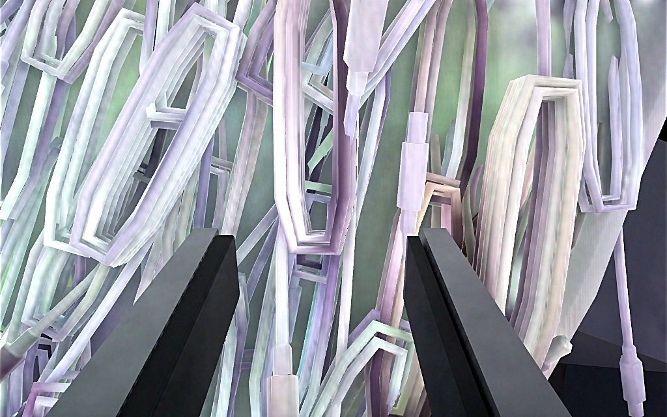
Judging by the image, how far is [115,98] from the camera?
0.15 metres

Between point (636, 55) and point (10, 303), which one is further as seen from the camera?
point (10, 303)

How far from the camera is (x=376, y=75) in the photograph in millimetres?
126

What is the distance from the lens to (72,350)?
136 mm

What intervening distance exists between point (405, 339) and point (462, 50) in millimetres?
91

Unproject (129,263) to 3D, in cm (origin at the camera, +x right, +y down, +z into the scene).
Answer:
(-5.9, 1.6, 13.4)

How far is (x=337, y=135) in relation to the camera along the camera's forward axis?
0.376 ft

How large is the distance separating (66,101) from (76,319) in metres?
0.07

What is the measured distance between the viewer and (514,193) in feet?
0.36

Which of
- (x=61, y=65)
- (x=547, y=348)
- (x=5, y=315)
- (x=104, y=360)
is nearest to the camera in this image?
(x=104, y=360)

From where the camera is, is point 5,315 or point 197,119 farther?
point 5,315

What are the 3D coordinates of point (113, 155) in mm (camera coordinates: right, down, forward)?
(-58, -14, 123)

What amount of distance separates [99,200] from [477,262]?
0.10 metres

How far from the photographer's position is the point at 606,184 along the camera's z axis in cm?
15.2

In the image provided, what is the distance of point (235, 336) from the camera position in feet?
0.42

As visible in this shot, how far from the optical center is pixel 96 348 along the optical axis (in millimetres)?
157

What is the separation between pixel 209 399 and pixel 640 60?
17.9 centimetres
